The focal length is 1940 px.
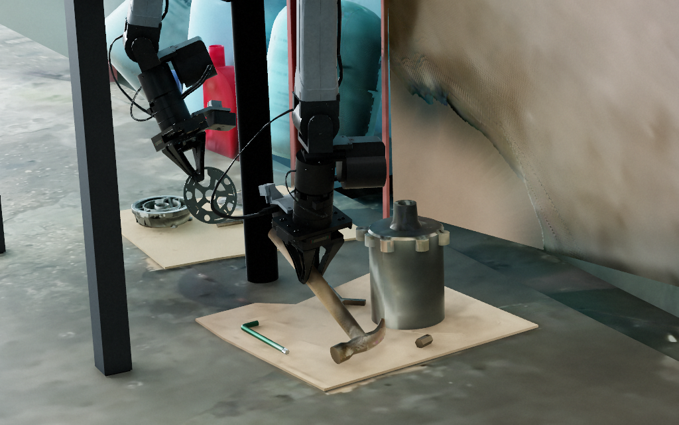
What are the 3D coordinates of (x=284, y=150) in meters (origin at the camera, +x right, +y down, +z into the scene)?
(-0.103, -0.117, 3.659)

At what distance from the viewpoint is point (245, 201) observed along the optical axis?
308.5 centimetres

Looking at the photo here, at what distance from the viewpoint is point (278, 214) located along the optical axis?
286.4 cm

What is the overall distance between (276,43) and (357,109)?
200mm

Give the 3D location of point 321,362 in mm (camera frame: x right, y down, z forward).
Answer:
(-26, 214, 2776)

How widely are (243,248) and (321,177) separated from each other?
0.563 m

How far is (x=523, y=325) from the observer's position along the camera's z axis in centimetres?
289.0

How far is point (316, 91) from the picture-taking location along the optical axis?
2701 millimetres

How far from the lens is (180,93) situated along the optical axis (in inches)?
129.17

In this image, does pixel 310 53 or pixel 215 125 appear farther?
pixel 215 125

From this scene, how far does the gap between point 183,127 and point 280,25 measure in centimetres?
50.2

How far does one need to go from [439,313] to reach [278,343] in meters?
0.250

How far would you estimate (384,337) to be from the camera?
9.383ft

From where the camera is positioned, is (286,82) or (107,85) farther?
(286,82)

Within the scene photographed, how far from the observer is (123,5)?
4.203 meters

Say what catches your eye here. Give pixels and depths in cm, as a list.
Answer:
- grey round plate (216, 175): 330.5 cm
- green hex key (246, 328): 289.5 cm
- silver round housing cover (151, 214): 338.0 cm

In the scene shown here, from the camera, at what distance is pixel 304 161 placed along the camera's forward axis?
2.741 meters

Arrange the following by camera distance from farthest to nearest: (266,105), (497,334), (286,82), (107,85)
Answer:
(286,82)
(266,105)
(497,334)
(107,85)
